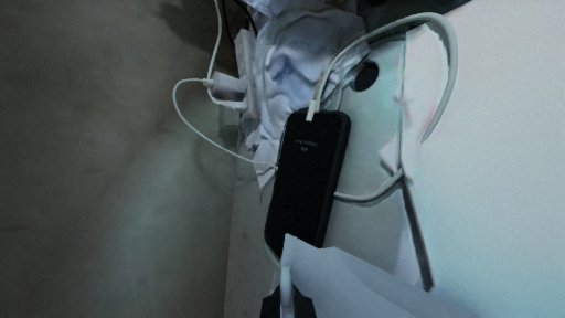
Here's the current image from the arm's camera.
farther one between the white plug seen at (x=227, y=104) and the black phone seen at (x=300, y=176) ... The white plug.
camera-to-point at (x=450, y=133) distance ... 9.2 cm.
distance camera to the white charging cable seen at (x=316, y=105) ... 16.9 cm.
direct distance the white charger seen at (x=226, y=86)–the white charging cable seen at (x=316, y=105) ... 13.7 cm.
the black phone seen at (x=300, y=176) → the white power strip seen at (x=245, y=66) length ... 18.2 cm.
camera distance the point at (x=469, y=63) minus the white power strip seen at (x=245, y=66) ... -15.9 cm.
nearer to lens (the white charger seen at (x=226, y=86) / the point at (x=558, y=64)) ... The point at (x=558, y=64).
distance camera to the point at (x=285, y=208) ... 19.2 cm.
